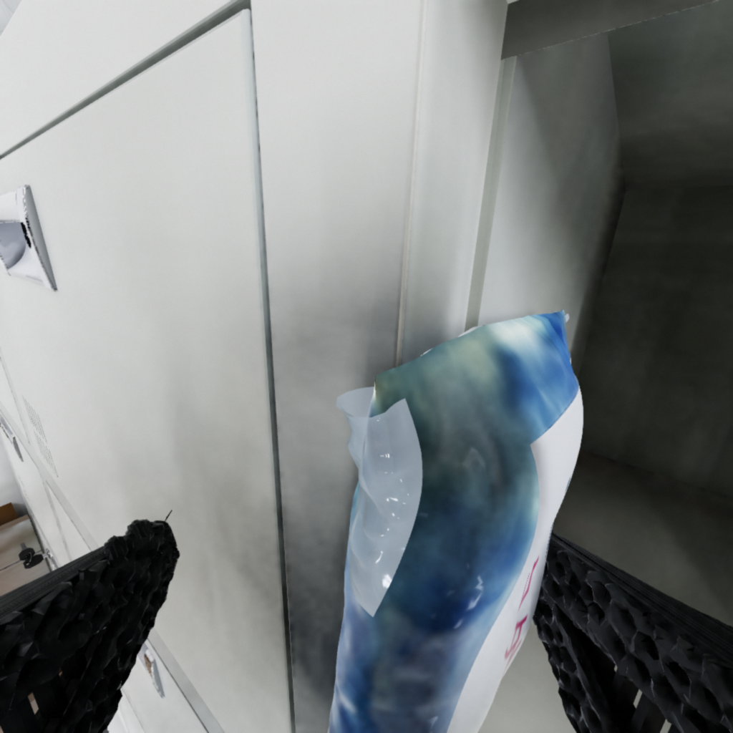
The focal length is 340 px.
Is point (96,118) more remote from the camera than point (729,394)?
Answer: No.
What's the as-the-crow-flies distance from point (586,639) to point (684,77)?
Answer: 18.4 cm.
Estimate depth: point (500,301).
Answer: 7.4 cm.
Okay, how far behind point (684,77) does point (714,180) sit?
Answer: 15.4 cm.
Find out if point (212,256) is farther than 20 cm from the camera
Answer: No.
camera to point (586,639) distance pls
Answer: 7.1 cm.
